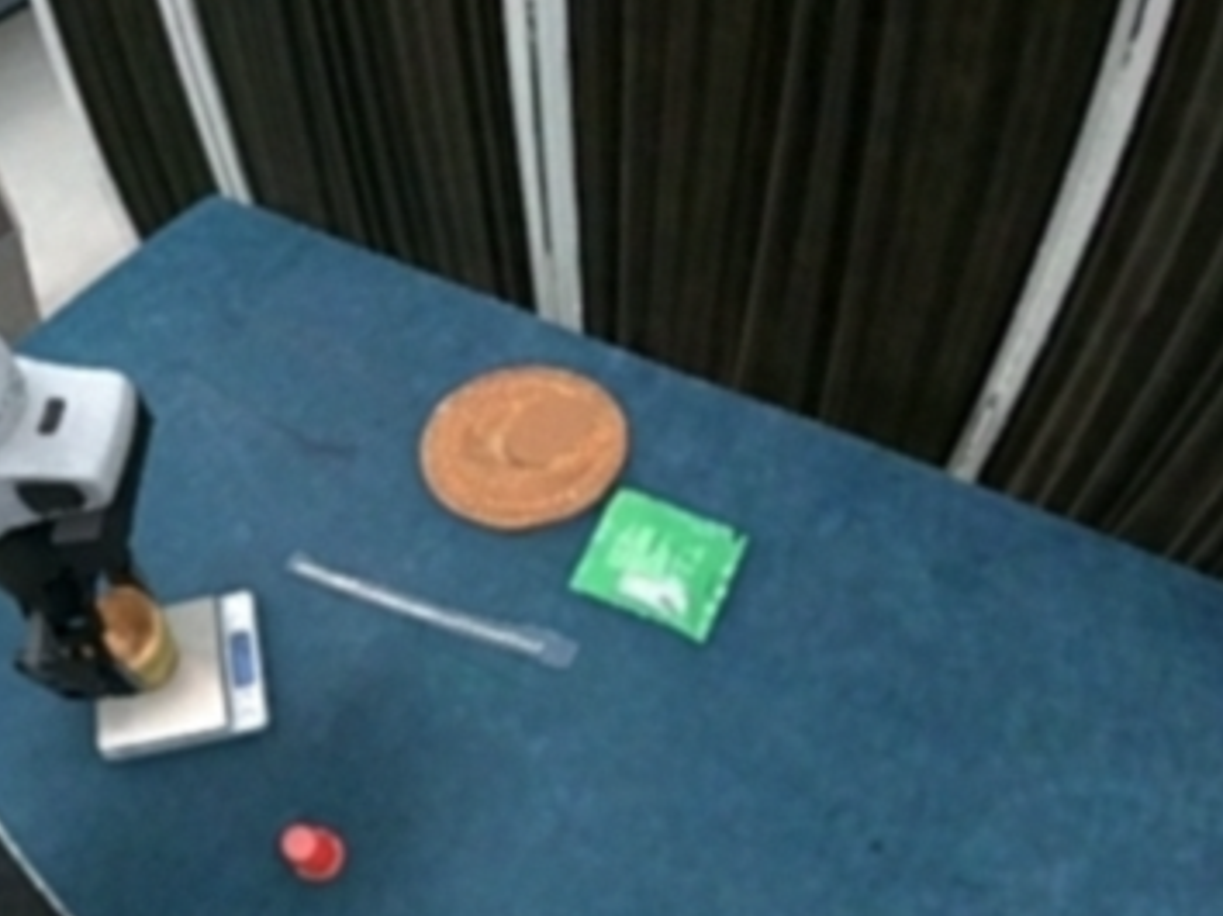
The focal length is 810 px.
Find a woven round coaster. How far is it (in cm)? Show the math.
Location: (519, 444)
Edge pixels: (422, 447), (628, 447)
Size in pixels = 628 - 422 = 206 px
Physical size ≈ 15.6 cm
Depth = focal length * physical size / size in pixels = 810 * 15.6 / 206 = 61.3 cm
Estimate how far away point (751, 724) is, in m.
0.452
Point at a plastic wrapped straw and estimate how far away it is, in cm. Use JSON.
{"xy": [533, 637], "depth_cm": 49.2}
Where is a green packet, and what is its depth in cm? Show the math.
Location: (658, 572)
Edge pixels: (594, 533), (725, 590)
Size in pixels = sqrt((725 - 594)^2 + (590 - 533)^2) = 143 px
Physical size ≈ 9.7 cm
Depth = focal length * physical size / size in pixels = 810 * 9.7 / 143 = 54.9 cm
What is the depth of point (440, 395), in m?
0.650
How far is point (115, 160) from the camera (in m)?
1.221
